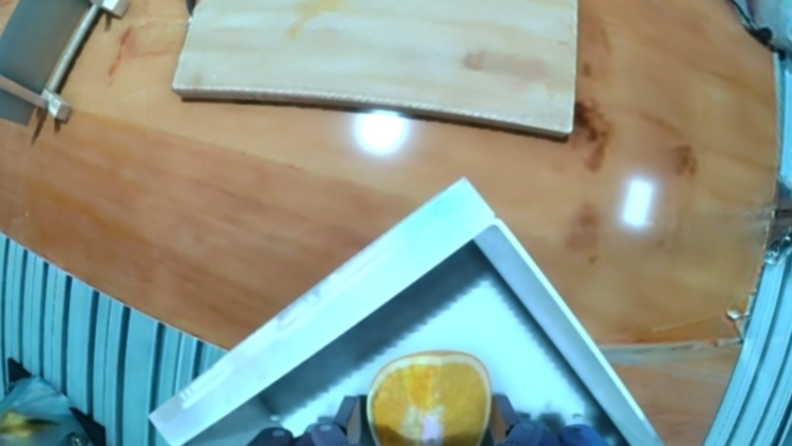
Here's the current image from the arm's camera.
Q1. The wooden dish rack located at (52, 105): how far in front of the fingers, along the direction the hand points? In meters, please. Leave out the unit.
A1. 0.090

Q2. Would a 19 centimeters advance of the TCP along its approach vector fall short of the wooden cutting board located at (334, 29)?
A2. no

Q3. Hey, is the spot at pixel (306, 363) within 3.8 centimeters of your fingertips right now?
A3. no

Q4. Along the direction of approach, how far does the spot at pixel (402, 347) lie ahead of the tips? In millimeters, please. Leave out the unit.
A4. 9

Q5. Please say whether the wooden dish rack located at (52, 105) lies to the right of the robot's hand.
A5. no

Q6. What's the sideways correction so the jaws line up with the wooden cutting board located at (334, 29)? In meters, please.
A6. left by 0.070

